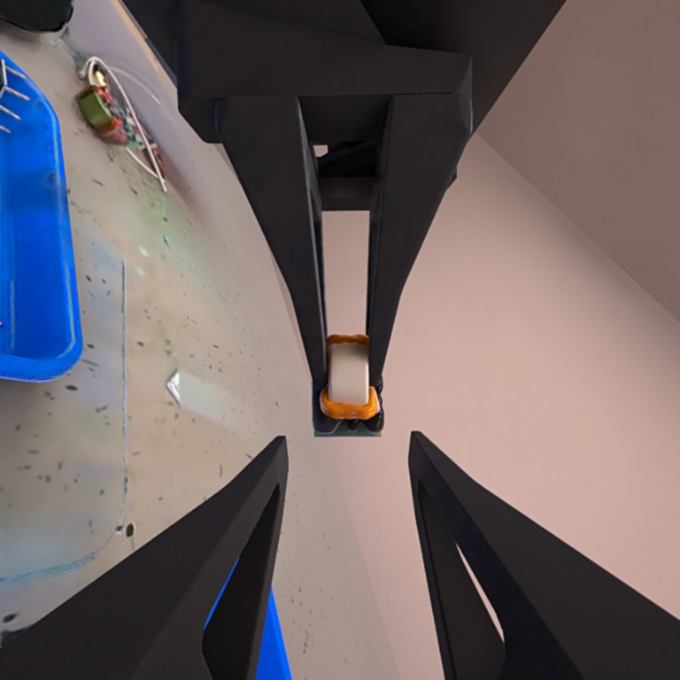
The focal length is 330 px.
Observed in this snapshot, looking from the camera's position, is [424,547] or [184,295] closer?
[424,547]

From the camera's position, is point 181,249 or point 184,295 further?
point 181,249

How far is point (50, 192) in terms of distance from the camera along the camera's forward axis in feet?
0.729

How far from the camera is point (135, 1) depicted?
75 millimetres

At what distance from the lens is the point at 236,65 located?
7.6 cm

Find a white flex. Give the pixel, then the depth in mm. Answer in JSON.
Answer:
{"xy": [150, 154], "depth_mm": 473}

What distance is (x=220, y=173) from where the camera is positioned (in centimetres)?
85.6

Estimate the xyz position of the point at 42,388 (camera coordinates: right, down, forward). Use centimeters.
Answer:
(-17.6, 2.9, 19.3)

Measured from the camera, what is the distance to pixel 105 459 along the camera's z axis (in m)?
0.212

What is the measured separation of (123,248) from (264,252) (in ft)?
2.207

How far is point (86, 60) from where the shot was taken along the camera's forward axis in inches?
16.24

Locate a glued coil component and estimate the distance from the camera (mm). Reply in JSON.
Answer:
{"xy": [351, 407], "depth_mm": 101}

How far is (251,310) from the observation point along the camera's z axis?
63.3cm

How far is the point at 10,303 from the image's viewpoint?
189 millimetres

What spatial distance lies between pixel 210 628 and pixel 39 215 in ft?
0.861

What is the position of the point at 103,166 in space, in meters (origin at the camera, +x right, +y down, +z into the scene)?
(-0.255, -0.187, 0.351)

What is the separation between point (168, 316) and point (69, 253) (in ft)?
0.469

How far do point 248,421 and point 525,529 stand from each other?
0.406 m

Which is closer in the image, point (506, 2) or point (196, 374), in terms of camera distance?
point (506, 2)
